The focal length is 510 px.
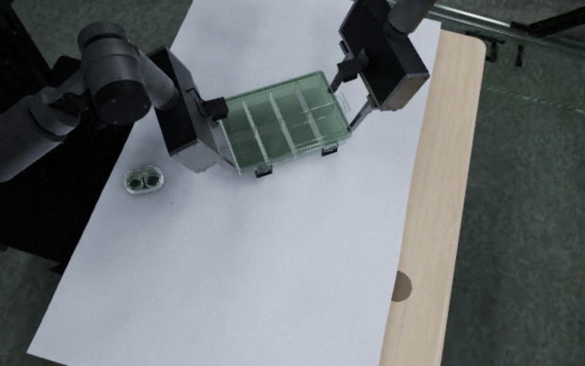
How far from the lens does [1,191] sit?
1146 mm

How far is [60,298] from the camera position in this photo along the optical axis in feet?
2.48

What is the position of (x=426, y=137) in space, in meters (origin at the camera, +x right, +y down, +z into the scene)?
(0.246, -0.083, 0.927)

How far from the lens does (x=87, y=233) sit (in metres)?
0.80

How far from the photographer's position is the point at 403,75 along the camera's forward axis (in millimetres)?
688

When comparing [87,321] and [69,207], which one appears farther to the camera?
[69,207]

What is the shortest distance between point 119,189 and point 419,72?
1.665 ft

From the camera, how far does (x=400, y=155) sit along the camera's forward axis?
2.905 feet

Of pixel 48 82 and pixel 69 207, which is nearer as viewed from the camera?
pixel 48 82

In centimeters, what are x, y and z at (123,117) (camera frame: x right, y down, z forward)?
(-17.3, -6.7, 51.8)

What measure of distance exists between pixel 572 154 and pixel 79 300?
153.1cm

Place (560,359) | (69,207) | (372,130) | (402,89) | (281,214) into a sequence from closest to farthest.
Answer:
(402,89) → (281,214) → (372,130) → (69,207) → (560,359)

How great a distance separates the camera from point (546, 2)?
190.7 cm

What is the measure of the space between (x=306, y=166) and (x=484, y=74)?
45.16 inches

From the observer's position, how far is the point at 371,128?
90.5cm

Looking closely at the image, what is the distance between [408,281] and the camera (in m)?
0.81

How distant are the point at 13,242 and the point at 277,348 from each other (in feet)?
2.28
